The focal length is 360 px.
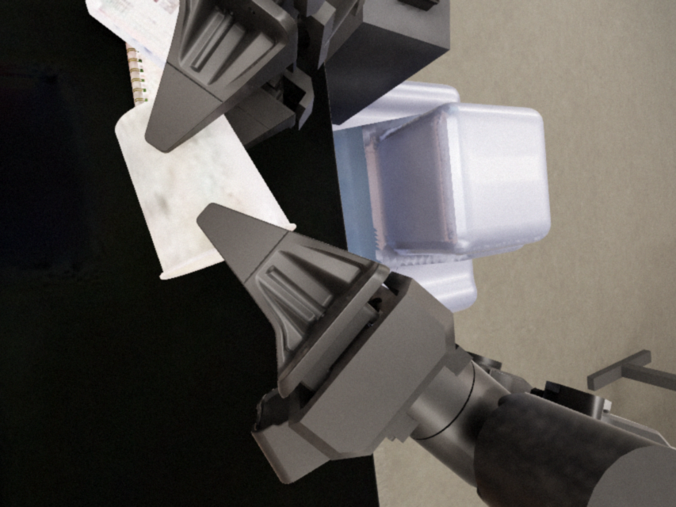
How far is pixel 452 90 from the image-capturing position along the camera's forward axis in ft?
3.115

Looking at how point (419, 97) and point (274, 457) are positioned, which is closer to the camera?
point (274, 457)

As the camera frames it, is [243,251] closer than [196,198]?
Yes

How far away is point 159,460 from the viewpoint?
1.097 ft

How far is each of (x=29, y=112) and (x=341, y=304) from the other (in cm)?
32.9

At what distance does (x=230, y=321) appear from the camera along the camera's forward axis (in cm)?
36.3

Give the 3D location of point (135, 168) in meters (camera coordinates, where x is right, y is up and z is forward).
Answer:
(-0.096, 0.041, 0.170)

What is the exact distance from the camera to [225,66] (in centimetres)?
15.0

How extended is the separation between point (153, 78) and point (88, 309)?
0.214m

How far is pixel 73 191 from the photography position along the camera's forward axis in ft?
0.993

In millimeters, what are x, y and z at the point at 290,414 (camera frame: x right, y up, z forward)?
(-16, -54, 120)

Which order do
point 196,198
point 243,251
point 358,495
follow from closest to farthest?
1. point 243,251
2. point 196,198
3. point 358,495

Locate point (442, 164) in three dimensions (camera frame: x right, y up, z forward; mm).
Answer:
(139, 118, 478)

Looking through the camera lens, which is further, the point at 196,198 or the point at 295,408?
the point at 196,198

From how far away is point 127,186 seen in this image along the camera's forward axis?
0.321 meters

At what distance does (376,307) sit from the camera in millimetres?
213

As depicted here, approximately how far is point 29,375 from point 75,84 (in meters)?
0.247

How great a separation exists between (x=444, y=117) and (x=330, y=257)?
1.320 feet

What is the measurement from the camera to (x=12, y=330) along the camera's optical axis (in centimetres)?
28.5

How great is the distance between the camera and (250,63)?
0.486 feet

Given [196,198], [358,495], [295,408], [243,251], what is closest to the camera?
[295,408]

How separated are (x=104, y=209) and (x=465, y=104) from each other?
0.442 m

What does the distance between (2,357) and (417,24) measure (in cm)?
56.7
